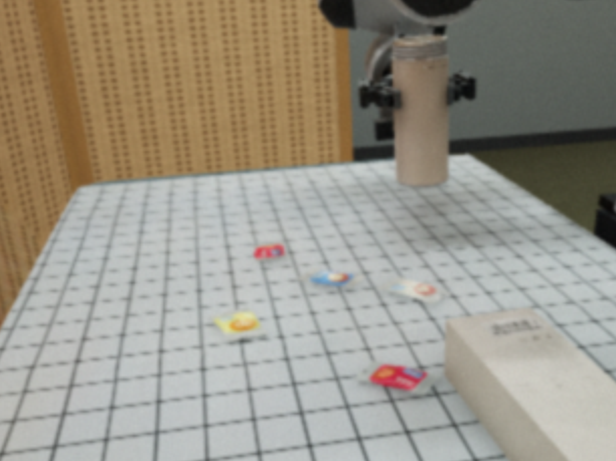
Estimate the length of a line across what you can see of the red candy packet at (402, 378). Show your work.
Real size ~ 6.3 cm
Endpoints: (364, 369), (432, 385)
Size in the image = sqrt((432 - 364)**2 + (385 - 369)**2) = 70 px
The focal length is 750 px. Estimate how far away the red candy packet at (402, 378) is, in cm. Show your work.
Distance = focal length * real size / size in the image = 750 * 6.3 / 70 = 67.5 cm
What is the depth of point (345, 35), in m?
1.823
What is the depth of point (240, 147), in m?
1.869
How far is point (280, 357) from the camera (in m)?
0.695
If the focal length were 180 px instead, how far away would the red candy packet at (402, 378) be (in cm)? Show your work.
Distance = focal length * real size / size in the image = 180 * 6.3 / 70 = 16.2 cm
